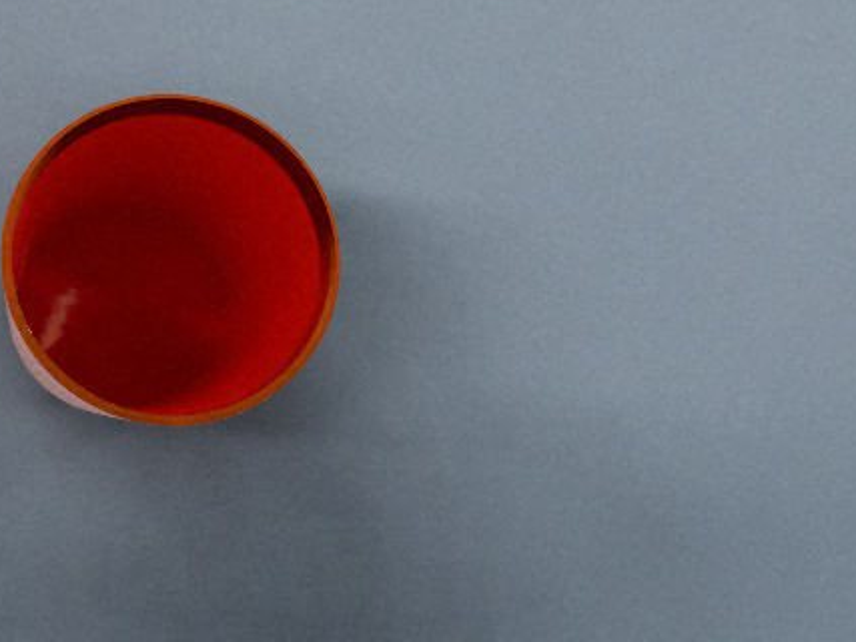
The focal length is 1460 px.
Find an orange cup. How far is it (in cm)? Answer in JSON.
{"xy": [189, 263], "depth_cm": 37.3}
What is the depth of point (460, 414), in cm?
39.7
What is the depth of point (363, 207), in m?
0.40
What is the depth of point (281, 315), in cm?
33.2
